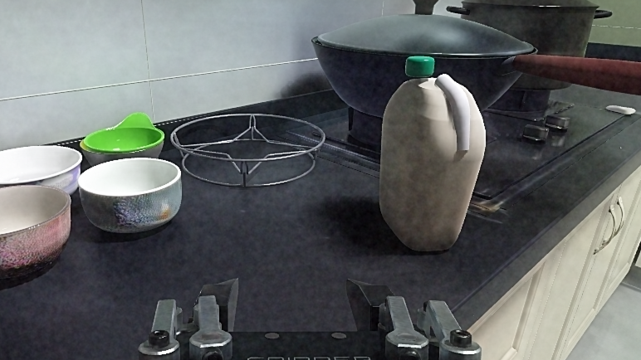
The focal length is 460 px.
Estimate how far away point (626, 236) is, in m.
1.30
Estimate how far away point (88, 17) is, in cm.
63.6
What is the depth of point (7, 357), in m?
0.35
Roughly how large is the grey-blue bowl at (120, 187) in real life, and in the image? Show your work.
True size ≈ 10.7 cm
Edges: (81, 202), (181, 188)
Apparent size = √((181 − 81)² + (202 − 188)²) = 101 px
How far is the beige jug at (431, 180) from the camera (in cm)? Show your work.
True size ≈ 17.8 cm
Edges: (428, 251), (436, 77)
Apparent size = √((436 − 428)² + (251 − 77)²) = 174 px
Distance = focal length × true size ÷ apparent size = 460 × 17.8 ÷ 174 = 47.1 cm
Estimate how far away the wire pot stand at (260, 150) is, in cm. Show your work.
True size ≈ 21.9 cm
Edges: (178, 150), (319, 150)
Apparent size = 319 − 178 = 141 px
Distance = focal length × true size ÷ apparent size = 460 × 21.9 ÷ 141 = 71.4 cm
